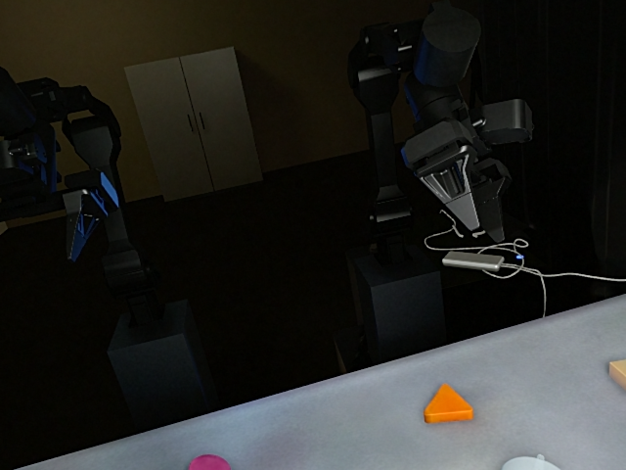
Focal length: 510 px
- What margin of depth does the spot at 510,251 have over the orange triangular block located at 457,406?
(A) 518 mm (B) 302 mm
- A
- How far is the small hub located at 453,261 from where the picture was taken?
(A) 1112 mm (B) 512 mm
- A
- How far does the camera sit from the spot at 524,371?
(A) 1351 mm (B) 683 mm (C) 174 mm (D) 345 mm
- B
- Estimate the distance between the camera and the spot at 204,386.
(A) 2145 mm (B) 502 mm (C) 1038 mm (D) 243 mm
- C
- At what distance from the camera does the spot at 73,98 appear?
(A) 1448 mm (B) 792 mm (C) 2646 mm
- B
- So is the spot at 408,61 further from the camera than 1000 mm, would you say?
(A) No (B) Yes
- A
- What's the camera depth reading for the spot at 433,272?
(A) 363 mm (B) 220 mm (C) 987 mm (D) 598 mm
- C
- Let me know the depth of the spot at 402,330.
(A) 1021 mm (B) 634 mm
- A
